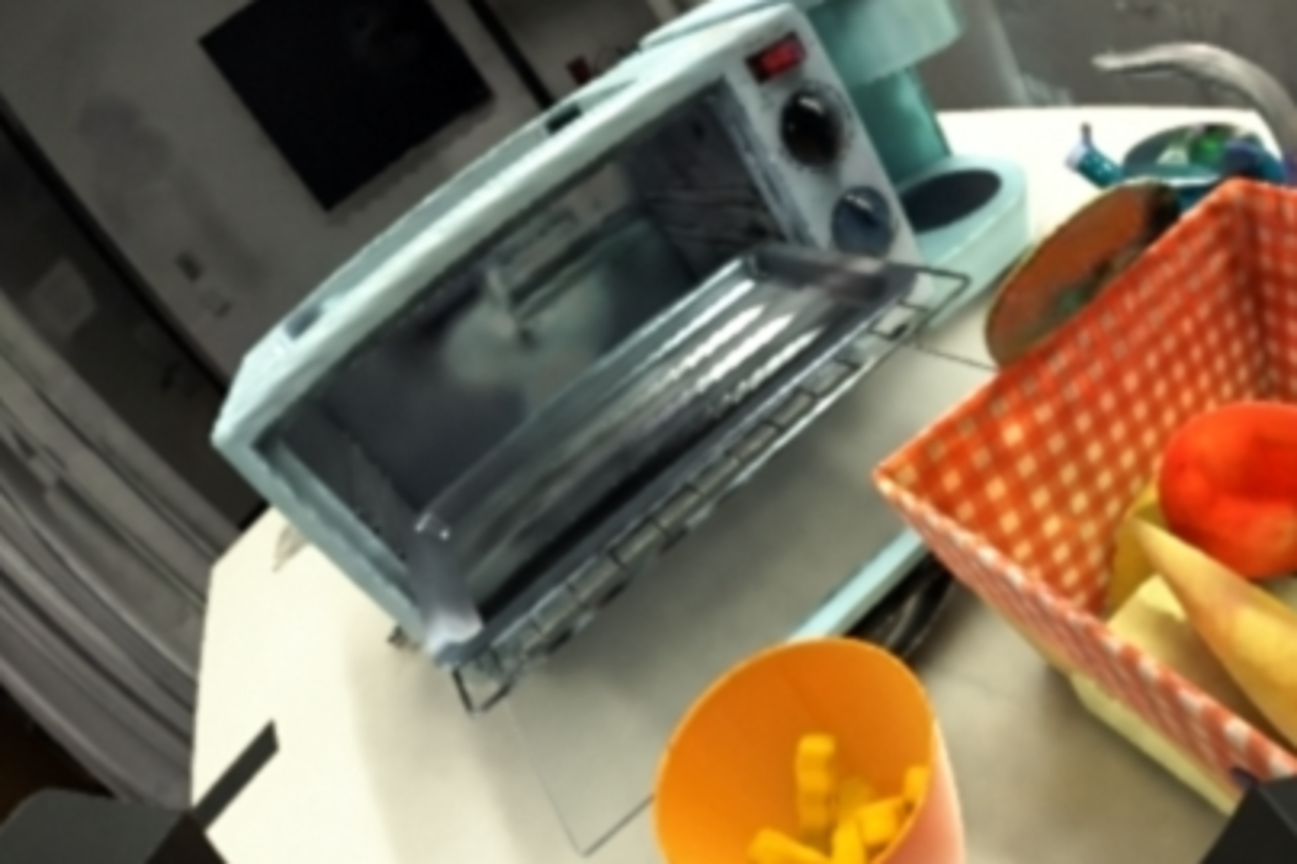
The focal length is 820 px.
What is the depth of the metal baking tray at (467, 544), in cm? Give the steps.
Actual size ≈ 22.1 cm
Opposite edges: (418, 610), (843, 253)
Apparent size = √((843 − 418)² + (610 − 253)²) = 555 px
Distance from the camera = focal length × actual size ÷ apparent size = 820 × 22.1 ÷ 555 = 32.7 cm
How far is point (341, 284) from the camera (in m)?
0.412
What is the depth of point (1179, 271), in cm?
23.6
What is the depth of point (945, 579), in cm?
28.4
